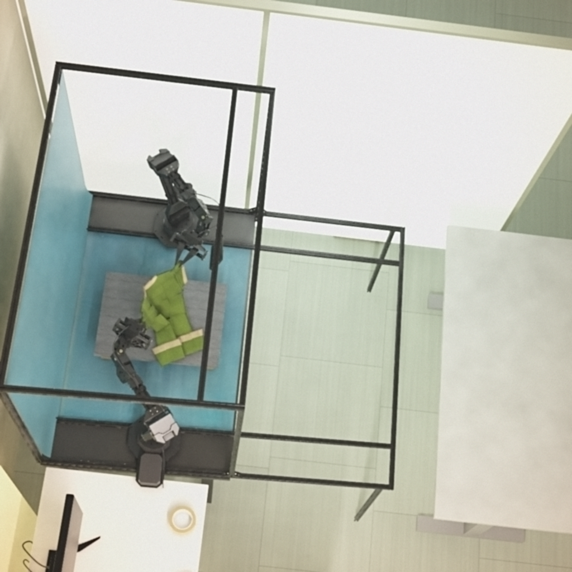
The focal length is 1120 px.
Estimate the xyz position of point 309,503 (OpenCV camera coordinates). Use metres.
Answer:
(0.109, 1.001, 5.178)

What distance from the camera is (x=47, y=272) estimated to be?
4.065m

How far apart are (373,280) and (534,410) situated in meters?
1.121

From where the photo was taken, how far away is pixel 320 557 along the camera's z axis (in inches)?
200.44

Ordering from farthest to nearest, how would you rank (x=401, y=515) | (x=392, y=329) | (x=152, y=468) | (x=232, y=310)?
(x=392, y=329) → (x=401, y=515) → (x=232, y=310) → (x=152, y=468)

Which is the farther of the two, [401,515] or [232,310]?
[401,515]

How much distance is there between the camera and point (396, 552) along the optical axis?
5125 mm

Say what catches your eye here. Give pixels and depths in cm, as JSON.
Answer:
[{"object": "tape roll", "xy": [174, 529], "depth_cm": 431.5}, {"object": "shirt", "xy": [161, 295], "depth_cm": 448.0}, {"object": "computer monitor", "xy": [69, 526], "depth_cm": 394.8}]

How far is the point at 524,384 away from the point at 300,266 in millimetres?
1379

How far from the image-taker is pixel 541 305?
191.68 inches

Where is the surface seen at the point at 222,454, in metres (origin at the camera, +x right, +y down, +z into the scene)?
(-0.253, 0.673, 4.487)

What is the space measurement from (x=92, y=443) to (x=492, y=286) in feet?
6.001

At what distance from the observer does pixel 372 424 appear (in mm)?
5338

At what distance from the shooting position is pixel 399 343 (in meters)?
4.698

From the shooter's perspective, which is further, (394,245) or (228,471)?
(394,245)

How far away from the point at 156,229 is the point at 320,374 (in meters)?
1.158

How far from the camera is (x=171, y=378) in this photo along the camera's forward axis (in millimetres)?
4584

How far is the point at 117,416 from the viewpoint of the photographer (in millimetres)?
4508
